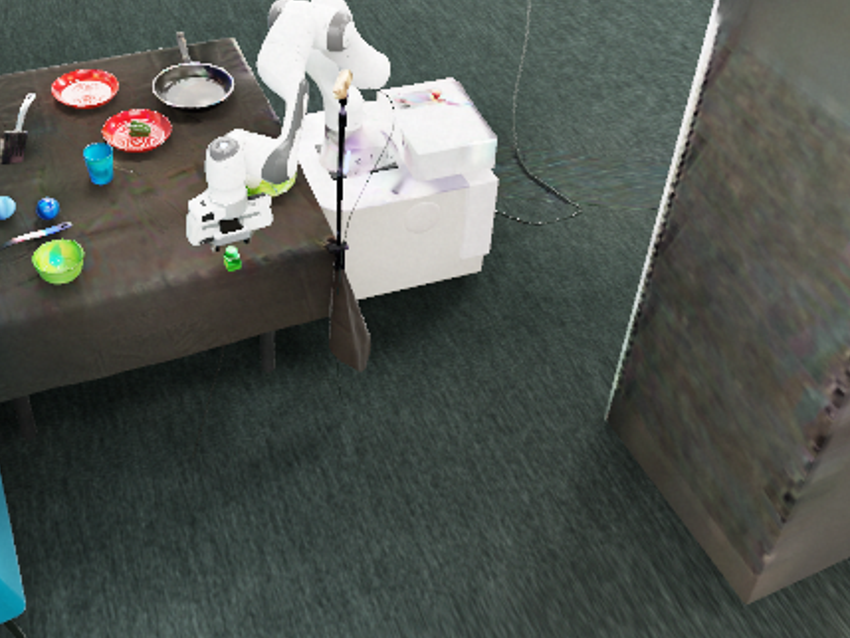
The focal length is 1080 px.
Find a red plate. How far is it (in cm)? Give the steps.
Location: (155, 119)
Edges: (103, 130), (170, 130)
Size in pixels = 170 - 103 = 67 px
True size ≈ 18.2 cm
Distance from the camera = focal length * true size / size in pixels = 1080 * 18.2 / 67 = 293.4 cm
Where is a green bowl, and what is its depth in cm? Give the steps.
Location: (54, 262)
Edges: (32, 261), (83, 261)
Size in pixels = 83 - 32 = 51 px
True size ≈ 11.6 cm
Distance from the camera = focal length * true size / size in pixels = 1080 * 11.6 / 51 = 245.6 cm
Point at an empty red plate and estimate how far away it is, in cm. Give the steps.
Location: (92, 96)
Edges: (52, 89), (116, 89)
Size in pixels = 116 - 52 = 64 px
True size ≈ 18.2 cm
Distance from the camera = focal length * true size / size in pixels = 1080 * 18.2 / 64 = 307.1 cm
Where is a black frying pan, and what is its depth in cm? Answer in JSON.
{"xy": [203, 82], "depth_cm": 321.8}
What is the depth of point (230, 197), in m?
2.434
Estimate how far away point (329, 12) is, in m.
2.632
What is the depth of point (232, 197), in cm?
243.6
